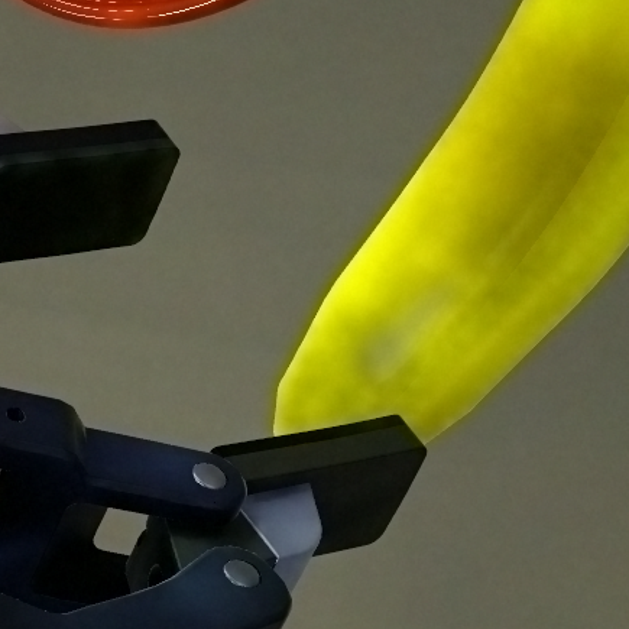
* **estimated depth of the spot at (527, 328):** 46.8 cm
* **camera range to the spot at (399, 461):** 42.1 cm
* **range to the spot at (90, 435):** 39.0 cm
